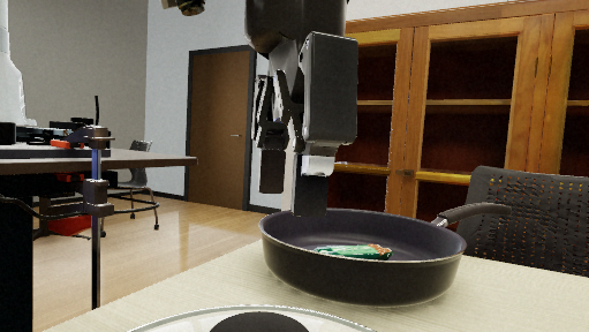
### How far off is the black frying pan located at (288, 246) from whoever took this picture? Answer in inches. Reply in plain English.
From the look of it, the black frying pan located at (288, 246) is 14.8 inches from the camera.

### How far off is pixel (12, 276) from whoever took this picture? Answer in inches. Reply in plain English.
From the look of it, pixel (12, 276) is 17.7 inches from the camera.

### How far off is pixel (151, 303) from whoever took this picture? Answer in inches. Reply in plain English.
From the look of it, pixel (151, 303) is 13.7 inches from the camera.

